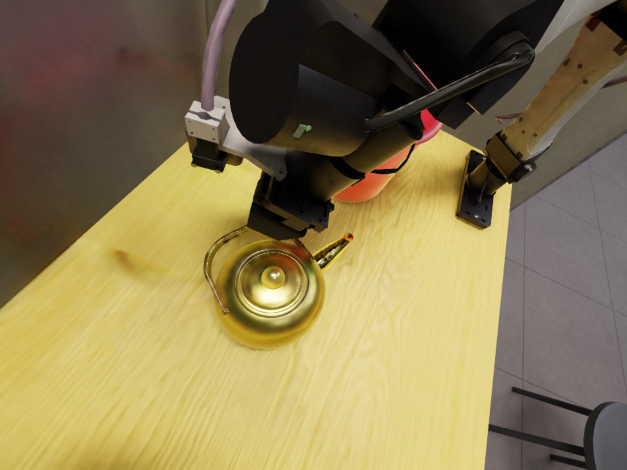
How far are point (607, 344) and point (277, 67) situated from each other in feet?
6.702

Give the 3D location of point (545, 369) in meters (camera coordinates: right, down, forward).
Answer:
(1.091, 0.632, 1.154)

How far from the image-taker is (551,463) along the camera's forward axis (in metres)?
0.988

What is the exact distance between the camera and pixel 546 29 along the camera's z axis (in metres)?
0.140

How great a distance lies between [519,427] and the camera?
3.389 ft

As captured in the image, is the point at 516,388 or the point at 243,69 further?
the point at 516,388

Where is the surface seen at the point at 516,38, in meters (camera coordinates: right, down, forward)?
(0.101, -0.098, 0.124)

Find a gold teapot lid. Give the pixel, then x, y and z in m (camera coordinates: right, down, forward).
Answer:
[261,291], at (-0.053, 0.059, 0.305)

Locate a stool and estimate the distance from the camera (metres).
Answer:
[603, 448], 0.614 metres

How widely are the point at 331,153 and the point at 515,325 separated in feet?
5.026

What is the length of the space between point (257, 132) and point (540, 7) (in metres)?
0.152

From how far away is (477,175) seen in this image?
0.512 metres

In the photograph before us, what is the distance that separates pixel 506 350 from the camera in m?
1.169

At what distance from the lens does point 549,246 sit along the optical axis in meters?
1.491

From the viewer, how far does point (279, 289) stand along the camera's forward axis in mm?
308

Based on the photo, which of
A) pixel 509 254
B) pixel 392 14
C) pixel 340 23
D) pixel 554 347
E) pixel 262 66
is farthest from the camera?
pixel 509 254

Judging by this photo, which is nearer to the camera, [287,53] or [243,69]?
[287,53]

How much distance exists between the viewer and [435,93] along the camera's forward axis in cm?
13.2

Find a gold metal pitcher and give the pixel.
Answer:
[298,318]

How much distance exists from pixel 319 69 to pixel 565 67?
36.0cm
